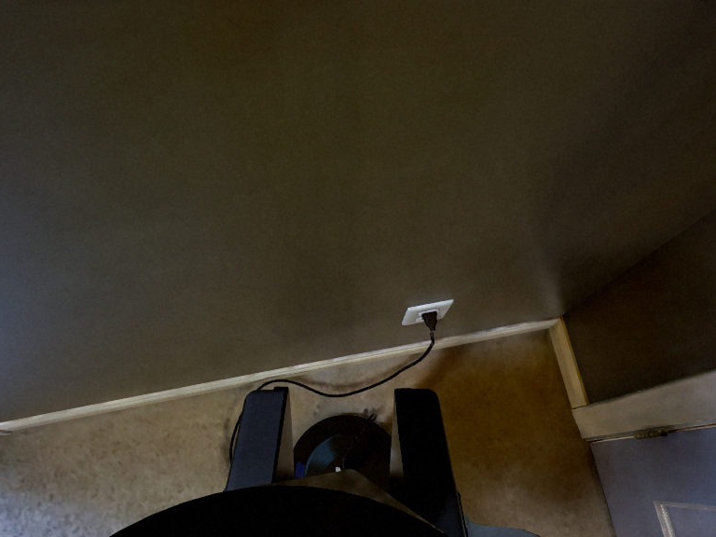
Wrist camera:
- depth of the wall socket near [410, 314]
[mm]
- That's 1023mm.
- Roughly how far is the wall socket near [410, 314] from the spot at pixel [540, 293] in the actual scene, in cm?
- Estimated: 22.2cm.
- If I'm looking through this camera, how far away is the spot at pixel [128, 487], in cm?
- 128.9cm or so.
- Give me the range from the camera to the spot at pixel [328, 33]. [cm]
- The camera is 33.6cm from the spot at pixel [328, 33].
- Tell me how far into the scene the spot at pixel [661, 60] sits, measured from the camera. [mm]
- Close to 433mm.
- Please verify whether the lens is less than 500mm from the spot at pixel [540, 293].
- Nope
